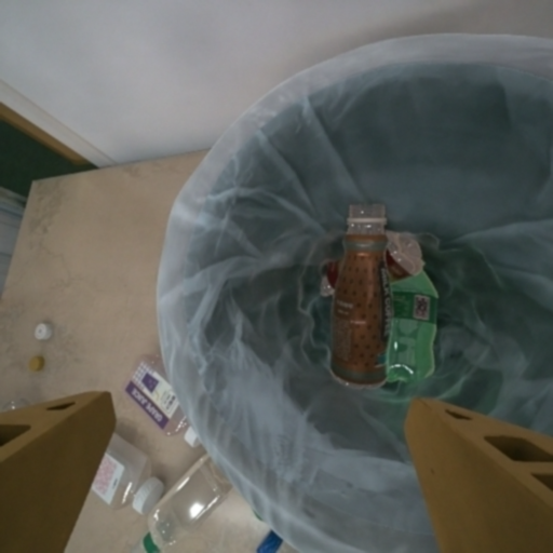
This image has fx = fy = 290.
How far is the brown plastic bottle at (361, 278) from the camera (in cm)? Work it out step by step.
Real span ~ 17.2 cm
Edge pixels: (361, 205), (361, 388)
Span in the image = 388 - 205 = 183 px
Depth = focal length * real span / span in the image = 290 * 17.2 / 183 = 27.3 cm
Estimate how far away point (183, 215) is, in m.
0.178
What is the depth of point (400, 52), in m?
0.155
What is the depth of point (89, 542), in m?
0.449
